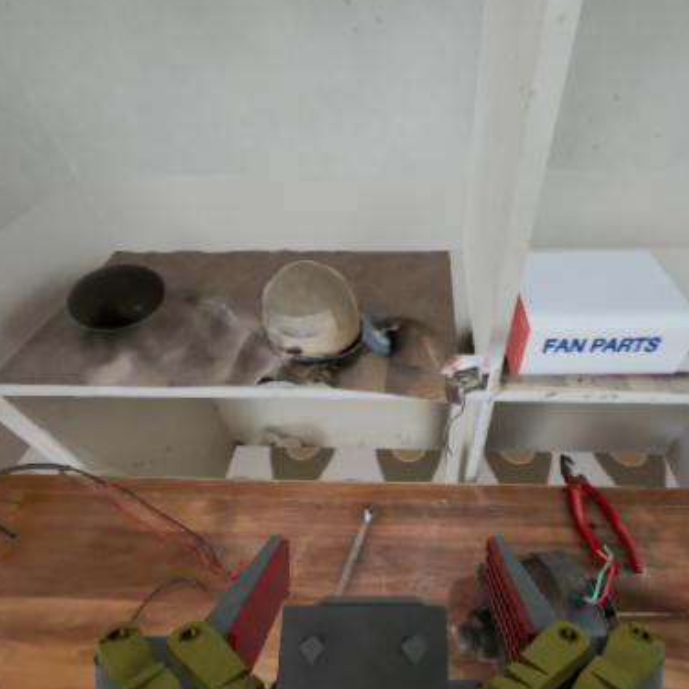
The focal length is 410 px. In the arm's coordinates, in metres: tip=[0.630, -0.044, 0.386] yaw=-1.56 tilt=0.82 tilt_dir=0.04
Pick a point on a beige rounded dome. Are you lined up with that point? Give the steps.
Beige rounded dome: at (299, 294)
Spot straight below the gripper: (405, 665)
Gap right in the image ~ -0.106 m
Gap up in the image ~ 0.289 m
Image right, in the arm's axes = (cos(yaw), sin(yaw)) = (cos(-1.56), sin(-1.56)) = (0.011, -1.000)
Image up, in the arm's axes = (-sin(yaw), cos(yaw)) = (1.000, 0.011)
Move = gap right * image right + gap up * image up = -0.106 * (0.011, -1.000) + 0.289 * (1.000, 0.011) = (0.288, 0.109) m
New position = tip + move = (0.630, -0.044) + (0.288, 0.109) = (0.918, 0.065) m
Length of the move = sqrt(0.288**2 + 0.109**2) = 0.308 m
Lined up (within 0.02 m)? 0.308 >= 0.02, so no
